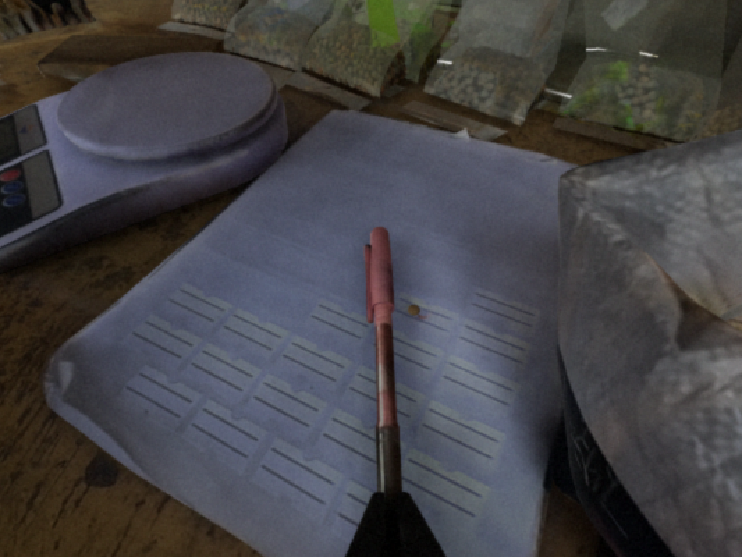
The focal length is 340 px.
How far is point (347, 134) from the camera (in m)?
0.27
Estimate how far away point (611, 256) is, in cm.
9.7
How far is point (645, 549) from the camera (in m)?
0.09
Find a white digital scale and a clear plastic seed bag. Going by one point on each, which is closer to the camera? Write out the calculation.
White digital scale: at (54, 145), depth ~ 23.0 cm
Clear plastic seed bag: at (508, 36), depth ~ 30.6 cm
Comparison: 23.0 < 30.6
Closer to the camera: white digital scale
